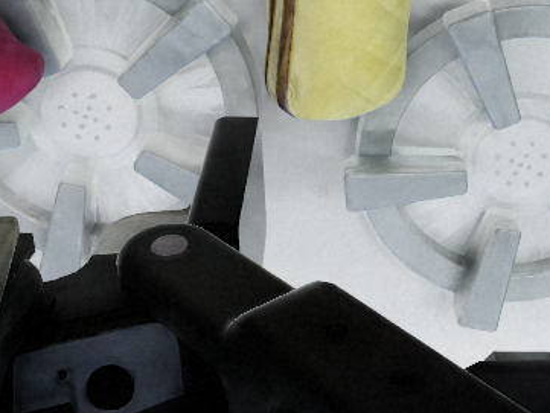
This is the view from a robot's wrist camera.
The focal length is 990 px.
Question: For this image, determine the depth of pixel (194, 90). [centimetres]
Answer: It's 39 centimetres away.

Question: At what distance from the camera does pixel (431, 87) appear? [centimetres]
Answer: About 38 centimetres from the camera.

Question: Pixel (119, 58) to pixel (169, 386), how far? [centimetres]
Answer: Around 27 centimetres.

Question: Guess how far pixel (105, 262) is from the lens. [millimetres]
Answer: I'd say 124 millimetres.

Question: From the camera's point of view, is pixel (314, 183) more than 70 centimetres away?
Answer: nope

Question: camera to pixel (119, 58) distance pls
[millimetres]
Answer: 377 millimetres.

